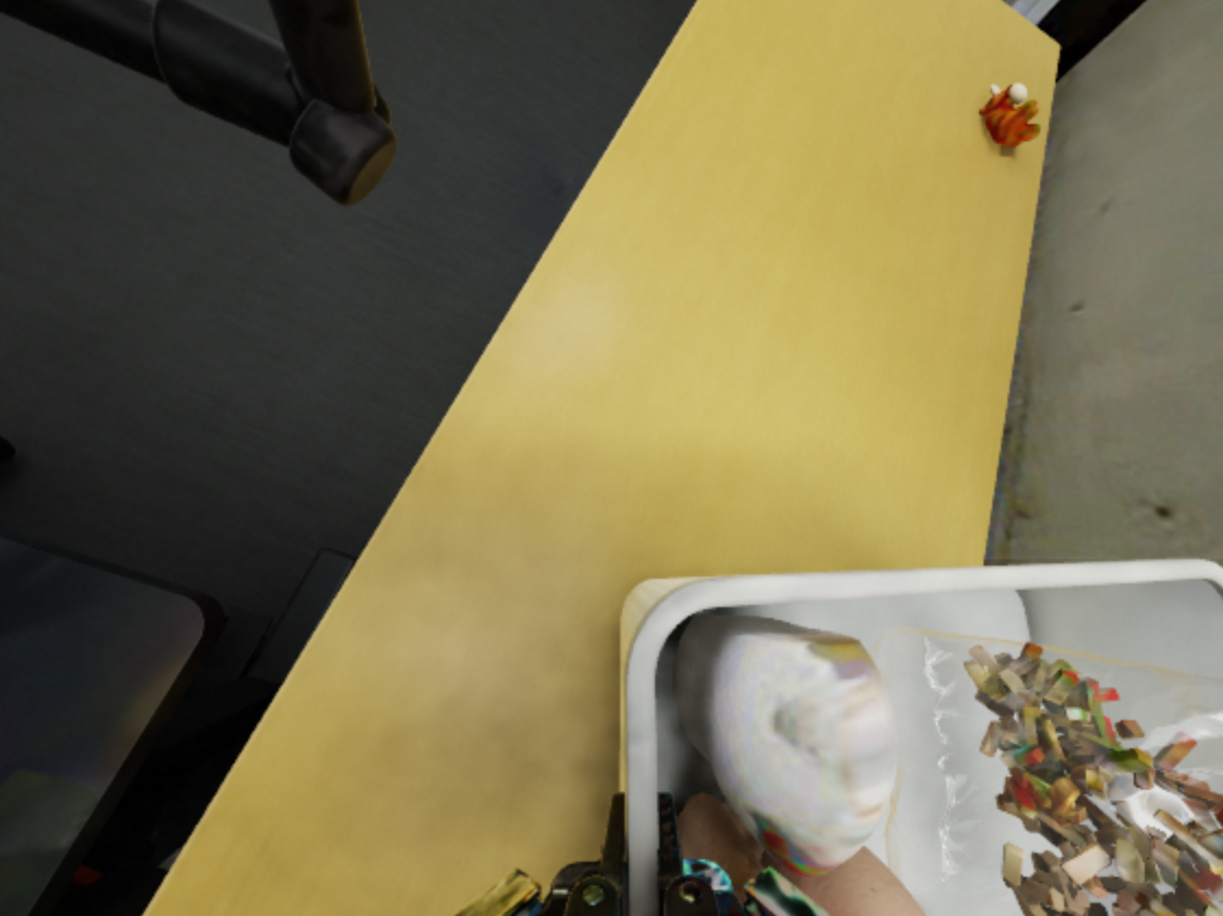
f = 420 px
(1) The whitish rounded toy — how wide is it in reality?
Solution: 2.4 in
